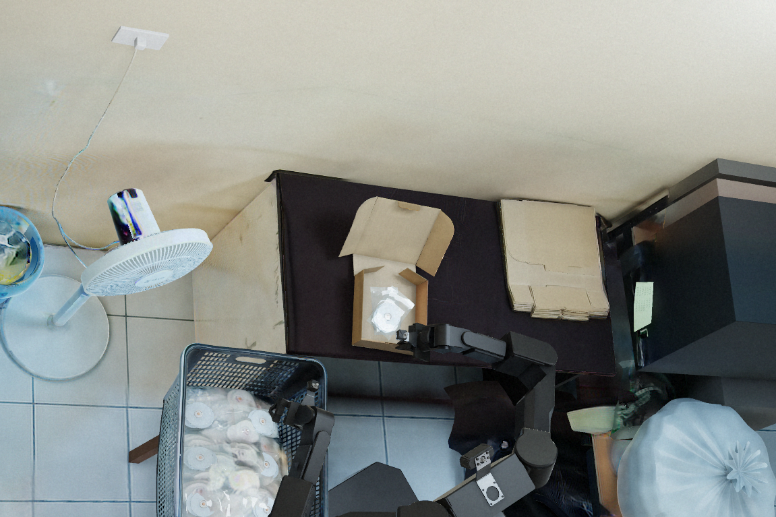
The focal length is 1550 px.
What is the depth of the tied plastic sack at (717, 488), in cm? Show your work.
True size ≈ 51.1 cm
Edge pixels: (619, 467), (773, 501)
Size in the image = √((773 − 619)² + (501 − 467)²) = 158 px
Distance from the camera = focal length × true size / size in the image = 1550 × 51.1 / 158 = 501.3 cm
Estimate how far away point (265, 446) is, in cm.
445.7
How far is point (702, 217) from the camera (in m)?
4.62
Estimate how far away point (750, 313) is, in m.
4.48
